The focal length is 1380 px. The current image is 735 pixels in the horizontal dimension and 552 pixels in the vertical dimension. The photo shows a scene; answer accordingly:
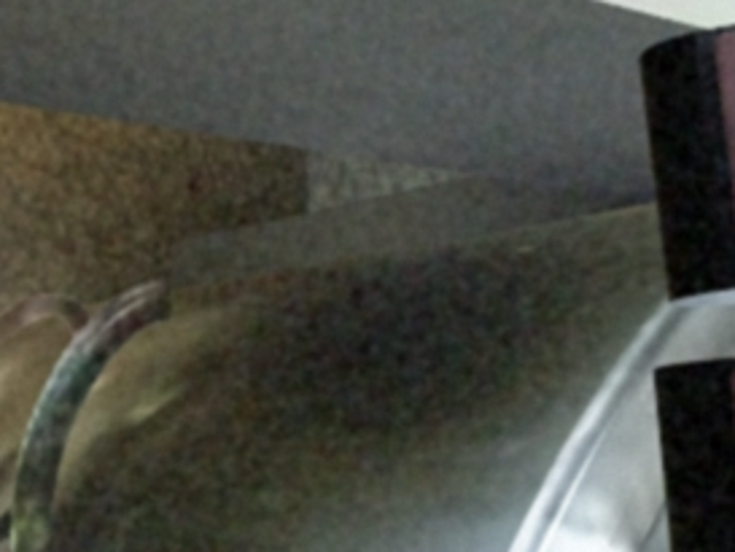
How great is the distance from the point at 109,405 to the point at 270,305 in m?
0.06

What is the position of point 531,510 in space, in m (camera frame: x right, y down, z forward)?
(0.031, 0.045, 0.267)

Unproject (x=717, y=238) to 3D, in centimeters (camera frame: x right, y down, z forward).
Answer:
(3.4, -0.4, 13.6)

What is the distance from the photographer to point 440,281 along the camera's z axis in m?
0.40

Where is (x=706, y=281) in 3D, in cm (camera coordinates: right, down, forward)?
(3.3, 0.1, 13.6)

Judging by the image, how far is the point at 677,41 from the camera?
14.0cm

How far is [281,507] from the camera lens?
1.065ft

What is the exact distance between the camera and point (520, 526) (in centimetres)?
26.7

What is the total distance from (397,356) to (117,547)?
89 mm

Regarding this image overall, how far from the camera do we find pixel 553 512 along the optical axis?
0.26 m

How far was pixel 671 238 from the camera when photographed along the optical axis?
0.14 metres

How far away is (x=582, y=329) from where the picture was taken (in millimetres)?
315

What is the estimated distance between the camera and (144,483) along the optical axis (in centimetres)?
37.7

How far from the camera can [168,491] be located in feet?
1.20
